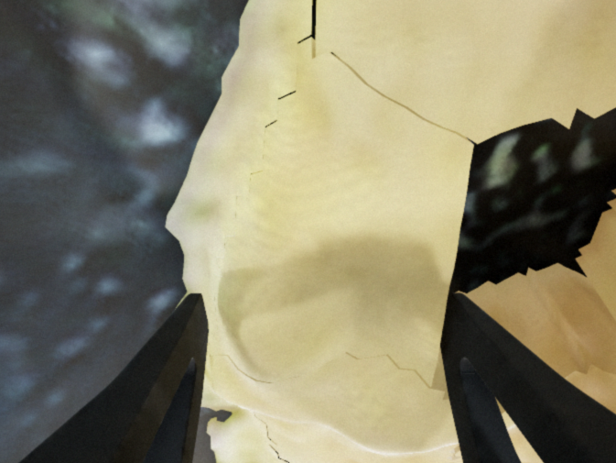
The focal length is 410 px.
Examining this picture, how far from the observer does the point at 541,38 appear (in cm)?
6.9

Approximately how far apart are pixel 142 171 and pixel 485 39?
2.95 inches

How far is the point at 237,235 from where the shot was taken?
0.331 ft

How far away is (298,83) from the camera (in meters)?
0.085

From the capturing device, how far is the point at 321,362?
0.110 m

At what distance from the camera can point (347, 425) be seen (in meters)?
0.118

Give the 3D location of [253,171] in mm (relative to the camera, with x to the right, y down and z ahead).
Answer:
(-13, -14, 96)

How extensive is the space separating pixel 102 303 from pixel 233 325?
37 millimetres

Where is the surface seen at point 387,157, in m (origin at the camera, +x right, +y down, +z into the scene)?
(0.016, -0.015, 0.082)

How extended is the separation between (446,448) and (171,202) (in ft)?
0.356

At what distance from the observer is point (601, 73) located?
0.072 metres

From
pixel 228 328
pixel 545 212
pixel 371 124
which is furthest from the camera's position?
pixel 545 212

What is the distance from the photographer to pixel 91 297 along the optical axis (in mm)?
104

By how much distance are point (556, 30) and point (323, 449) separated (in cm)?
13.6

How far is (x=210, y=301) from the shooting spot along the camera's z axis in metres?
0.114

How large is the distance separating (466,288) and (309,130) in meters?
0.099

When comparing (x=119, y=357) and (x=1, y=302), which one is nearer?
(x=1, y=302)

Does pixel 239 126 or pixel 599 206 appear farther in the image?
pixel 599 206

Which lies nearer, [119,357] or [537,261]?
[119,357]

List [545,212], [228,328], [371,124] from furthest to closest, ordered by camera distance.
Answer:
[545,212] → [228,328] → [371,124]

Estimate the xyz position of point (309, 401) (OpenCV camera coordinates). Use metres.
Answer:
(0.000, 0.049, 0.119)

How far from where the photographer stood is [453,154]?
8.4 cm

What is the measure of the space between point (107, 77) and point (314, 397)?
9.6 centimetres
